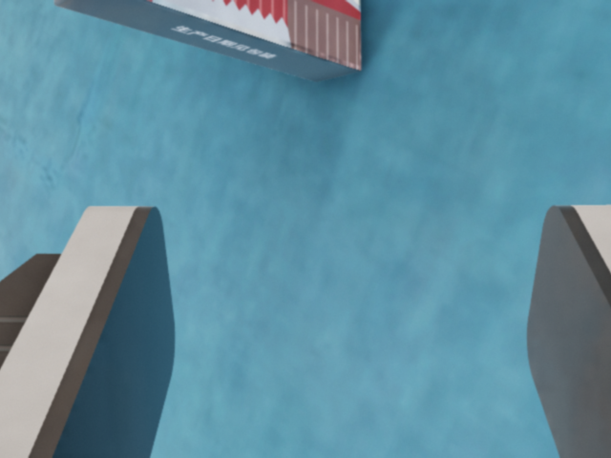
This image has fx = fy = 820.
(1) Say which is nearer to the lens: point (555, 12) or point (73, 242).
Solution: Point (73, 242)
(2) Depth check: is point (553, 273) in front of point (192, 283) from the camera's point of view? True or false?
Solution: True
(3) Estimate depth: point (471, 332).
Solution: 0.225 m
